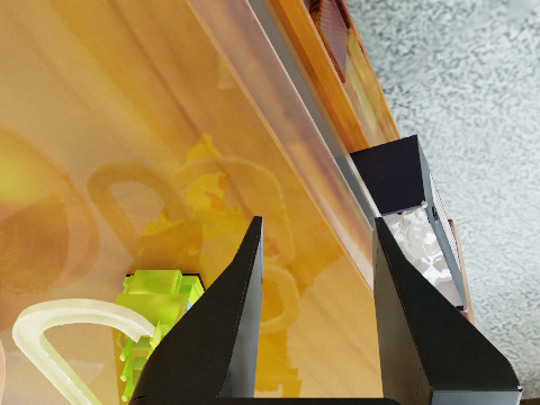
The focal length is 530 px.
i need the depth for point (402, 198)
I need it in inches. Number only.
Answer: 18.6
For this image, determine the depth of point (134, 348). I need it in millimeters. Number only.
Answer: 331
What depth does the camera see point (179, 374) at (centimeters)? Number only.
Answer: 12.1
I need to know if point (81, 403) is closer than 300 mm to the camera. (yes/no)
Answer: No.
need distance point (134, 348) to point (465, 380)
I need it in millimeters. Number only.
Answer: 256
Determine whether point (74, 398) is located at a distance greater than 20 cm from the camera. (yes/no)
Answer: Yes.
